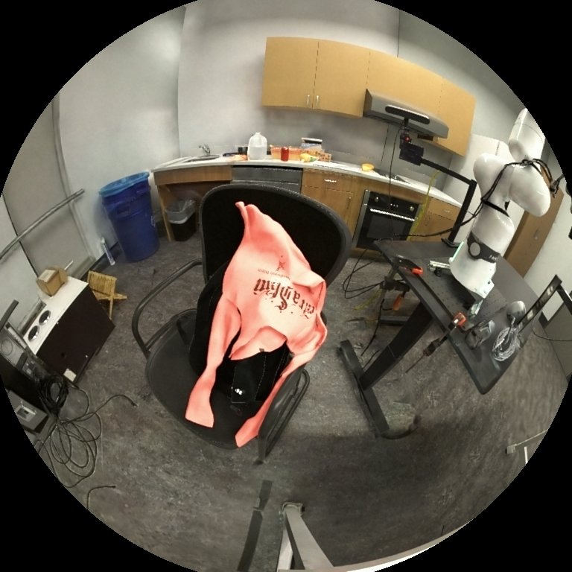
**Question:** Which object lies further away from the lens, the play stove at (57, 333) or the cabinet door at (325, 94)?
**Answer:** the cabinet door

**Question:** Which object lies further away from the lens, the spot at pixel (264, 178) or the spot at pixel (250, 191)?
**Answer:** the spot at pixel (264, 178)

**Question:** Which object lies further away from the lens, the spot at pixel (415, 256) or the coral-red sweatshirt at (277, 272)?
**Answer:** the spot at pixel (415, 256)

**Question:** Which object lies further away from the lens, the spot at pixel (407, 197) or the spot at pixel (485, 338)?
**Answer:** the spot at pixel (407, 197)

